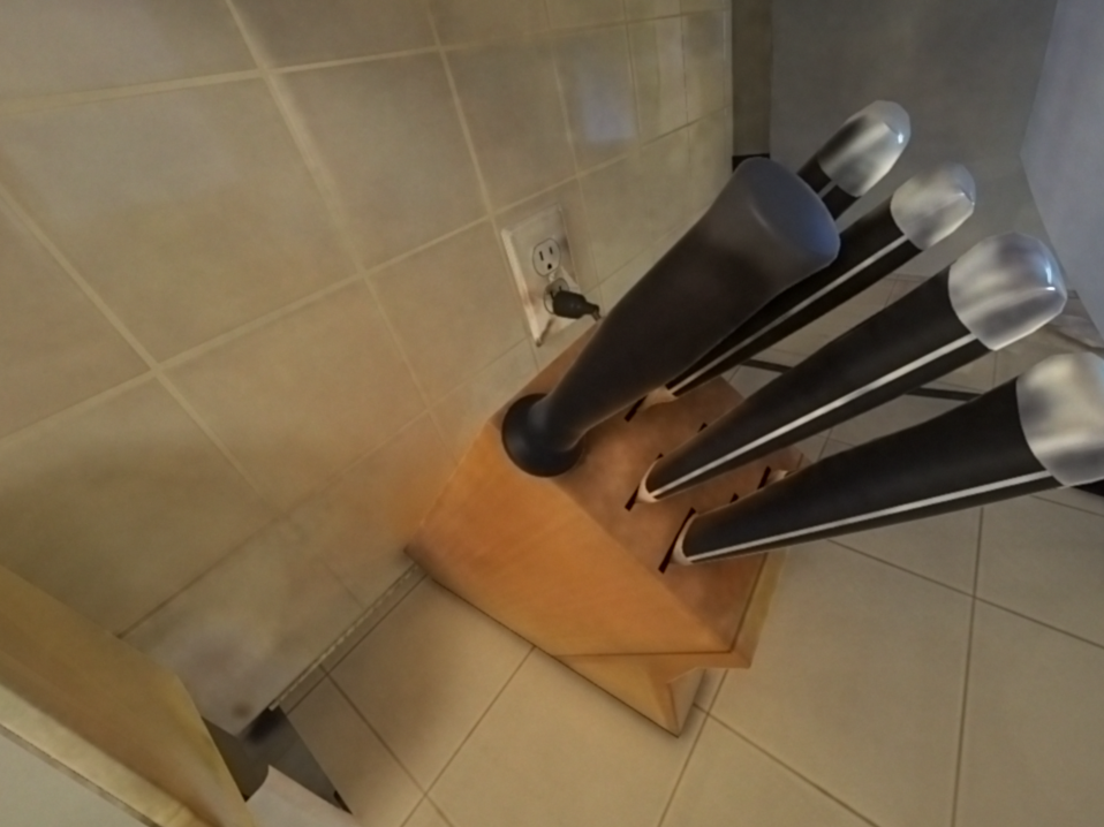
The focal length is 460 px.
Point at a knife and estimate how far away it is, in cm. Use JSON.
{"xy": [1005, 295], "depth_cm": 7.9}
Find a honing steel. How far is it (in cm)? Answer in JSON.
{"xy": [637, 358], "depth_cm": 10.5}
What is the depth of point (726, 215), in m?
0.078
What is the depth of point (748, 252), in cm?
7.8
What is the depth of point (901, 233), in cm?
10.8
